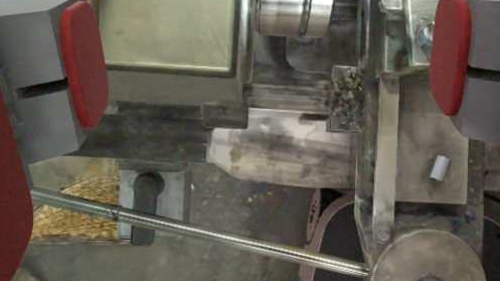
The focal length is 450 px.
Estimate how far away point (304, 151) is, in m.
0.532
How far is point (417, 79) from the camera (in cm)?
38.1
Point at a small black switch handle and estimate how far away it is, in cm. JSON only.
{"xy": [148, 189], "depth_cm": 54.1}
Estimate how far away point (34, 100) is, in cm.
10.2
